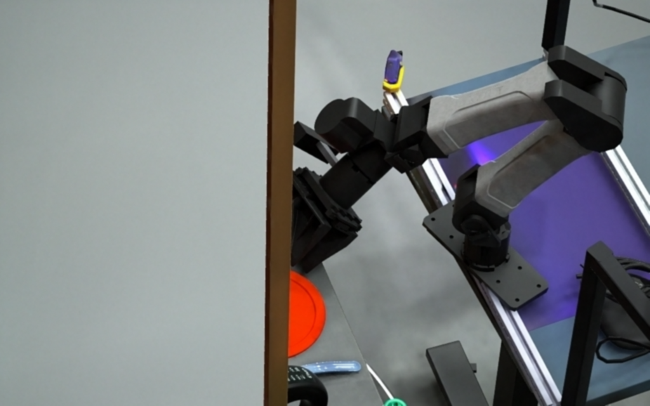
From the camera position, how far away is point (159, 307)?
220.4 cm

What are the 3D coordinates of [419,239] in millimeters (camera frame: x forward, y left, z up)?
(4659, -171, -66)

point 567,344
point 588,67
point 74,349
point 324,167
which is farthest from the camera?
point 324,167

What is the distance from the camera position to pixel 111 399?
2.284m

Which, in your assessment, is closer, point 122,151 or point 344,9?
point 122,151

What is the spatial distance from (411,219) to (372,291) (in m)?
0.181

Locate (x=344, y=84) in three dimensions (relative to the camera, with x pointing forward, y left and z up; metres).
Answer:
(4.892, -0.037, 0.226)

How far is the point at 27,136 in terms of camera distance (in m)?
1.980

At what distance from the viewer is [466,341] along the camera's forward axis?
451.7 centimetres

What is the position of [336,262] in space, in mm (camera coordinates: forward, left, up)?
(4620, -21, -108)

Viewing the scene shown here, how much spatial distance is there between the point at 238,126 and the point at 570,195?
1.713 meters

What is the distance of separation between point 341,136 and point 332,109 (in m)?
0.042

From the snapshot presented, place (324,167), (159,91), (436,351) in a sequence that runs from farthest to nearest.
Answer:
(324,167) → (436,351) → (159,91)

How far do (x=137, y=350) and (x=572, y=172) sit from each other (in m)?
1.600

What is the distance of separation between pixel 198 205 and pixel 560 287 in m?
1.560

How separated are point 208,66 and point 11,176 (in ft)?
0.581

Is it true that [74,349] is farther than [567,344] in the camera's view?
No

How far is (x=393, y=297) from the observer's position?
4574mm

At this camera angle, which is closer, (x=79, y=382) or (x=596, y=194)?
(x=79, y=382)

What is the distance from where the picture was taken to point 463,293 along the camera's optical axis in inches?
180.46

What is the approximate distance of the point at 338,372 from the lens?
3410 millimetres

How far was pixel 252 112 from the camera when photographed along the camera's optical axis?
2050mm

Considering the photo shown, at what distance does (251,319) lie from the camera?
7.427ft
